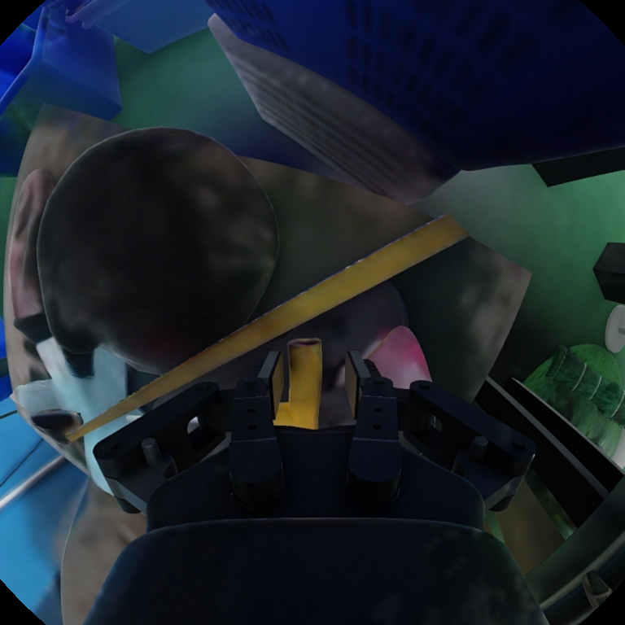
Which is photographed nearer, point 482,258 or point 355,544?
point 355,544

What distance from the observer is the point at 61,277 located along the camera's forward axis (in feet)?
0.475

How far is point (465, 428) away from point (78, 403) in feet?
1.024

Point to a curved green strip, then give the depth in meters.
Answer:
[614, 397], 0.544 meters

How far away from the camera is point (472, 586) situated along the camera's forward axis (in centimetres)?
1.5

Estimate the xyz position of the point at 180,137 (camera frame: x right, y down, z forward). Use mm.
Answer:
(-82, -109, 140)

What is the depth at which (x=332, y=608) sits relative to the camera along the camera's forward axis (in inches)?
0.55

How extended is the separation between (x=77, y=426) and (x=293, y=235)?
0.957ft

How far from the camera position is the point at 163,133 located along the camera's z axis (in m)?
0.139

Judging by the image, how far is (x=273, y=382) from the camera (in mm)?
121

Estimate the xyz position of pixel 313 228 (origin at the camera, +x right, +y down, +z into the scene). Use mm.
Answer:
(1, -49, 161)

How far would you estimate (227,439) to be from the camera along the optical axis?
18.2 centimetres

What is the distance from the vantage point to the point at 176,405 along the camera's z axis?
0.090 m

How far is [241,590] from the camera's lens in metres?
0.016

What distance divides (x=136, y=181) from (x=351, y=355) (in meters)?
0.164

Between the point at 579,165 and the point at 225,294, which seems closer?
the point at 225,294

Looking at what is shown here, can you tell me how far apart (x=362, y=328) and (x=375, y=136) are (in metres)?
0.275

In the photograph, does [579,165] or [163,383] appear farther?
[579,165]
